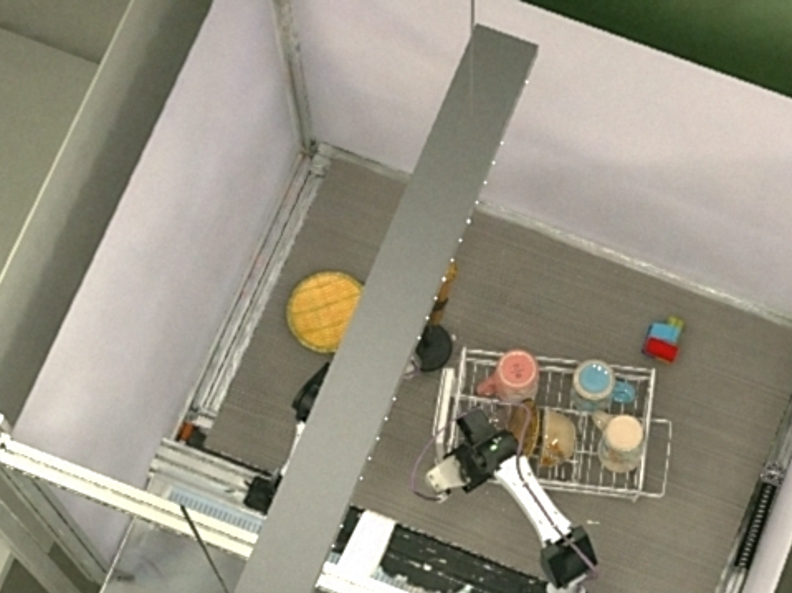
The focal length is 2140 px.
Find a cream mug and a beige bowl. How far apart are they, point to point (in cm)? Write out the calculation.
Cream mug: at (620, 436), depth ≈ 428.3 cm
Beige bowl: at (559, 440), depth ≈ 430.5 cm
Gap in the image plane ≈ 12.1 cm
Depth gap = 430.5 - 428.3 = 2.2 cm
Total distance = √(gap in the image plane² + depth gap²) = √(12.1² + 2.2²) = 12.3 cm
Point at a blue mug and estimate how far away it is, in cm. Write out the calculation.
Location: (601, 379)
Edges: (572, 386), (632, 386)
Apparent size = 632 - 572 = 60 px
Physical size ≈ 12.4 cm
Depth = focal length · physical size / apparent size = 2140 · 12.4 / 60 = 442.3 cm
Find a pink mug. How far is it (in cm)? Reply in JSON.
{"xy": [516, 385], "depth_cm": 433.1}
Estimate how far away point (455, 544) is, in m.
4.427
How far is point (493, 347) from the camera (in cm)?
452.3
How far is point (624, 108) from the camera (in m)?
3.923
